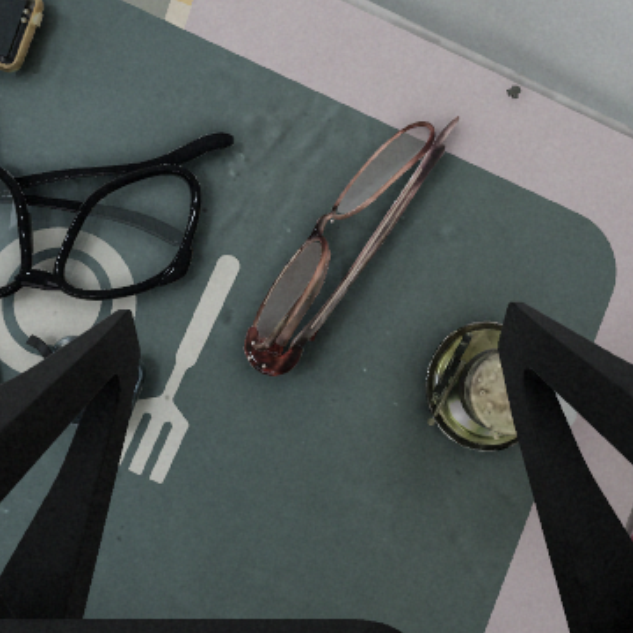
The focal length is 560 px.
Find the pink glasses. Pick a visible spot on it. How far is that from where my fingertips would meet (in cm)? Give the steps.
Where the fingertips would meet: at (317, 328), depth: about 12.8 cm
Pink glasses: at (282, 313), depth: about 25.8 cm
Ahead = object depth - fingertip depth = 25.8 - 12.8 = 13.0 cm
Right of the fingertips: about -1.3 cm
Down from the fingertips: about 1.2 cm
Total distance = sqrt(ahead^2 + right^2 + down^2) = sqrt(13.0^2 + (-1.3)^2 + 1.2^2) = 13.1 cm
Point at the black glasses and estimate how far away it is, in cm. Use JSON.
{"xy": [102, 250], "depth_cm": 26.7}
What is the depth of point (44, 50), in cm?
28.0
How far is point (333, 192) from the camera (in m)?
0.288
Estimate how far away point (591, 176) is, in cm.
30.3
